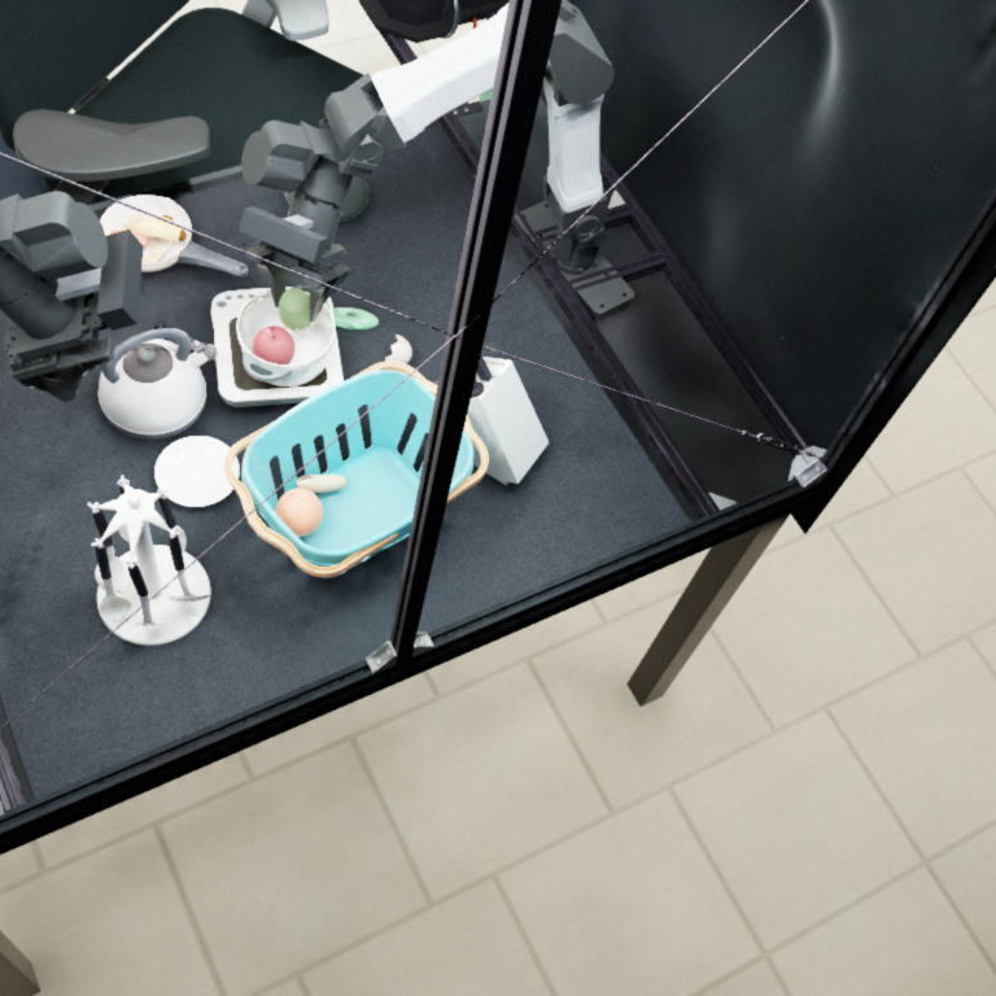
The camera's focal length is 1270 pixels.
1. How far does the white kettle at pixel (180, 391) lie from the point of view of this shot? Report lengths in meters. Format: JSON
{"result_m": 1.50}
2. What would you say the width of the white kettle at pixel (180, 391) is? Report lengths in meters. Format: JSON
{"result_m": 0.13}
